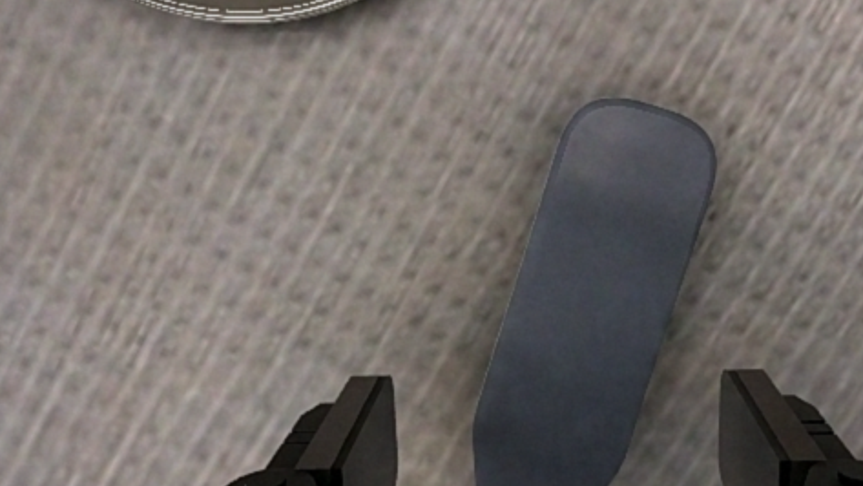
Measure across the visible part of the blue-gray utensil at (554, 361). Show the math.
Physical size ≈ 3.9 cm
Edges: (496, 343), (645, 389)
Size in the image = √((645 − 496)² + (389 − 343)²) = 156 px
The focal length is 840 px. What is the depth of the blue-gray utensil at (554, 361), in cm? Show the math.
Depth = focal length × physical size ÷ size in the image = 840 × 3.9 ÷ 156 = 21.0 cm
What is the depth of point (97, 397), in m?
0.236
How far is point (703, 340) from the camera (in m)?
0.237
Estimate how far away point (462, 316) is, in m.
0.234
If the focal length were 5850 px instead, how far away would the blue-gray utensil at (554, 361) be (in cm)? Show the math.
Depth = focal length × physical size ÷ size in the image = 5850 × 3.9 ÷ 156 = 146.2 cm
